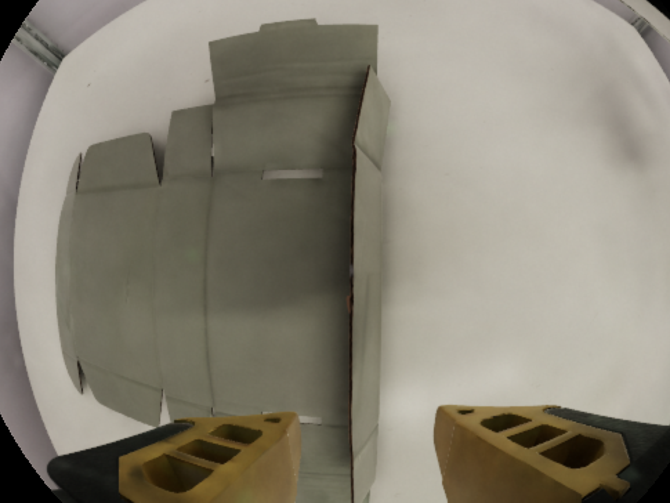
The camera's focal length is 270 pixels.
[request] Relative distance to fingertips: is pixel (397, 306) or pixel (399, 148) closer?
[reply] pixel (397, 306)
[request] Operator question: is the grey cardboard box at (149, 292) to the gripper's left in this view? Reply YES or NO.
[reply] YES
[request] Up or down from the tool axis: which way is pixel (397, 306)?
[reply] up
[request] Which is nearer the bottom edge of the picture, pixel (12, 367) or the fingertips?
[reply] the fingertips
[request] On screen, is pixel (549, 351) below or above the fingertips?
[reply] above
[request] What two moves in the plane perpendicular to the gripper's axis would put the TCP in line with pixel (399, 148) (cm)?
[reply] right by 3 and up by 11
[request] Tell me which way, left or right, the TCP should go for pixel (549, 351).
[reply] right
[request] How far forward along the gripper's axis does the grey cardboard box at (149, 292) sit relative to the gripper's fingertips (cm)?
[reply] 6
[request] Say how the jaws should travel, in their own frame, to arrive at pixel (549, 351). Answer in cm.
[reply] right by 13, down by 2 and forward by 6
